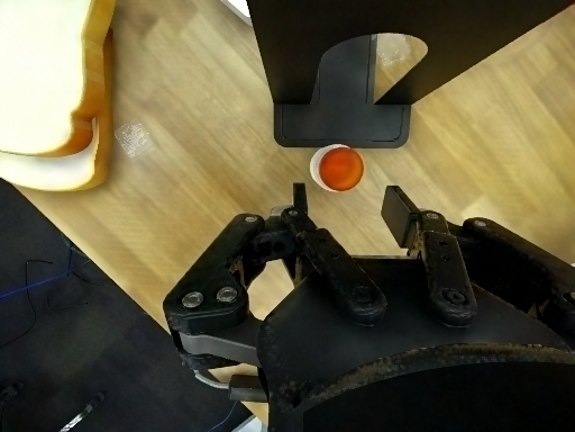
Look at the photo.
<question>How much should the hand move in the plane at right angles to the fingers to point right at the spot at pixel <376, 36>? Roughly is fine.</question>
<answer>4cm right; 9cm up</answer>
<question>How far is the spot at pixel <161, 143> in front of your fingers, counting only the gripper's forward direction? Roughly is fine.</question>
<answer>about 8cm</answer>
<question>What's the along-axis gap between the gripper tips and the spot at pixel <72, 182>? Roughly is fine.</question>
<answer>about 5cm</answer>
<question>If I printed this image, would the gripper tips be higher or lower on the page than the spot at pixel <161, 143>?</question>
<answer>lower</answer>
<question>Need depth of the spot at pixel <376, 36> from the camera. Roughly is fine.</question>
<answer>about 22cm</answer>
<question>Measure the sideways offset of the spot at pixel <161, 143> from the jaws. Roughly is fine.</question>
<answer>15cm left</answer>
